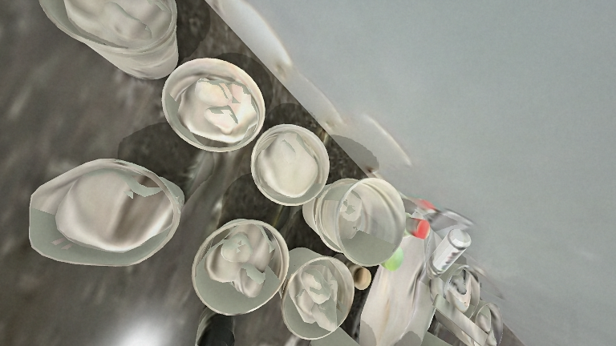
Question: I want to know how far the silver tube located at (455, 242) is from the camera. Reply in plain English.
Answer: The estimated depth of the silver tube located at (455, 242) from the camera is 0.173 meters.

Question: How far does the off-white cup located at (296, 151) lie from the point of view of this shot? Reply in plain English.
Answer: The estimated depth of the off-white cup located at (296, 151) from the camera is 0.149 meters.

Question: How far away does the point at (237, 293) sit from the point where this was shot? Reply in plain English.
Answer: The point at (237, 293) sits 0.145 meters from the camera.

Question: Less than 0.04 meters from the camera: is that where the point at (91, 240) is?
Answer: no

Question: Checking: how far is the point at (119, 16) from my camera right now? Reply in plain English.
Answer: In camera coordinates, the point at (119, 16) has a depth of 0.110 meters.

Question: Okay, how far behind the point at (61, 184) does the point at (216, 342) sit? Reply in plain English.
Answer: Seen from the camera, the point at (216, 342) lies further off than the point at (61, 184) by about 0.025 meters.

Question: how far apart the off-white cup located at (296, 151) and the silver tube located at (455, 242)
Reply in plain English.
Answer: Measured point to point, the off-white cup located at (296, 151) and the silver tube located at (455, 242) are 0.156 meters apart.

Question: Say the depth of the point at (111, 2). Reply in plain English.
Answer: The depth of the point at (111, 2) is 0.111 meters.

